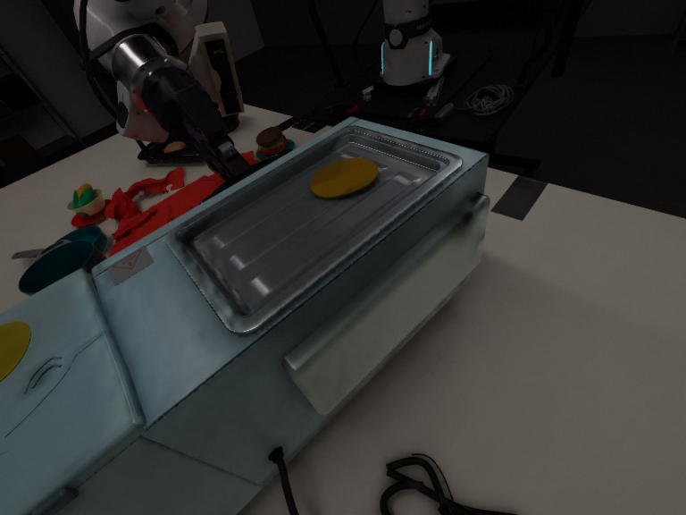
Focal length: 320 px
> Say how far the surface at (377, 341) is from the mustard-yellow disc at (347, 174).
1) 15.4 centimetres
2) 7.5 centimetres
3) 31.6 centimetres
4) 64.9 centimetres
1
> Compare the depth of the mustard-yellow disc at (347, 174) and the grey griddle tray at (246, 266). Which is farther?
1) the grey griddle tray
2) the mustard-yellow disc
2
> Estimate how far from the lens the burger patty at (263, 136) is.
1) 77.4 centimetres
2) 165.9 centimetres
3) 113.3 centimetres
1
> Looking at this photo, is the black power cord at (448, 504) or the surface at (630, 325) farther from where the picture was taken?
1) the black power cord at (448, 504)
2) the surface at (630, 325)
2
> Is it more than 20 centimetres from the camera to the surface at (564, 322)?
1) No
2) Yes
2
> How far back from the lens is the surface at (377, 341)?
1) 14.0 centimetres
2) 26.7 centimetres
2
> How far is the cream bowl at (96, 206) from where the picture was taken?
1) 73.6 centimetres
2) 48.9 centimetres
1
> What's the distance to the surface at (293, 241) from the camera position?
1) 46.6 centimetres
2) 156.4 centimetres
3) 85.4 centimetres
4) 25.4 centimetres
4
